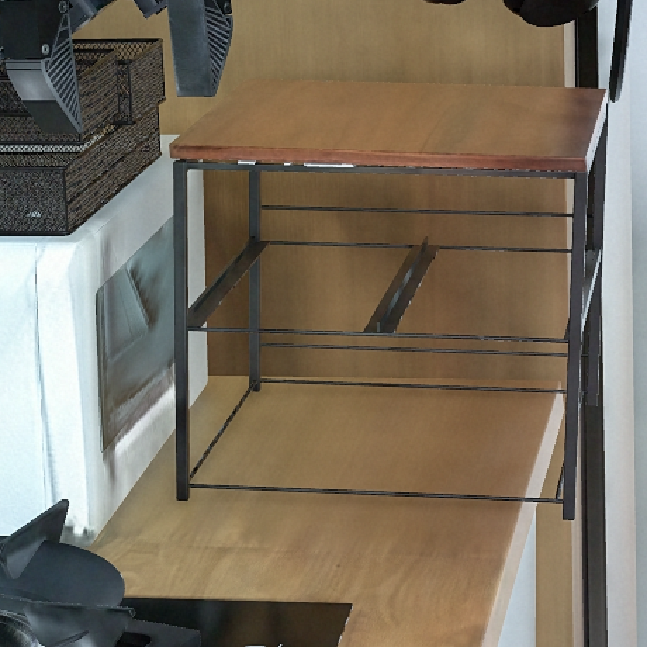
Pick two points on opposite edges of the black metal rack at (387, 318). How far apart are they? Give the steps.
Real size: about 32.2 cm
Opposite edges: (174, 295), (600, 311)
Size in the image = sqrt((600 - 174)^2 + (311 - 295)^2) = 426 px
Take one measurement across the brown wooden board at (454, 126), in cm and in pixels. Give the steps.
Real size: about 30.3 cm
Opposite edges: (197, 119), (600, 131)
Size in the image = sqrt((600 - 197)^2 + (131 - 119)^2) = 403 px
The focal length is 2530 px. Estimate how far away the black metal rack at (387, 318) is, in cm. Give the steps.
Depth = focal length * real size / size in the image = 2530 * 32.2 / 426 = 191.2 cm
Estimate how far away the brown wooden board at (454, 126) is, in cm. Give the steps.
Depth = focal length * real size / size in the image = 2530 * 30.3 / 403 = 190.2 cm
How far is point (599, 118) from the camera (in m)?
1.941
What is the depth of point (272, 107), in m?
1.962
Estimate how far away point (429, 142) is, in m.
1.820
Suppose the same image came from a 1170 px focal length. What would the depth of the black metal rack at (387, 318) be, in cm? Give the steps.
Depth = focal length * real size / size in the image = 1170 * 32.2 / 426 = 88.4 cm
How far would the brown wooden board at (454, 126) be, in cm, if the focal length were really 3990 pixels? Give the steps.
Depth = focal length * real size / size in the image = 3990 * 30.3 / 403 = 300.0 cm
